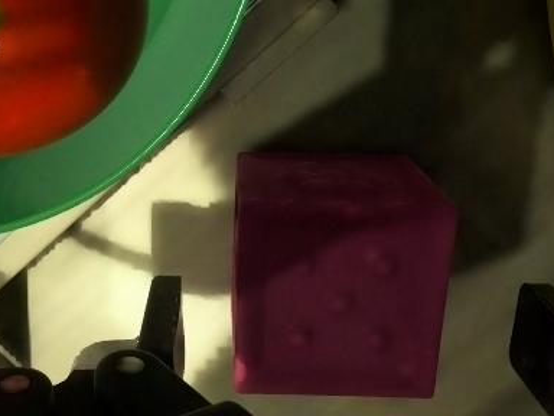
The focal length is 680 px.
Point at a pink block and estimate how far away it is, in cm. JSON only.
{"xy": [372, 231], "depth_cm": 17.1}
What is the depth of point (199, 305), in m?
0.231
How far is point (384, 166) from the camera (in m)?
0.207
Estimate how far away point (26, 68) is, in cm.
13.6
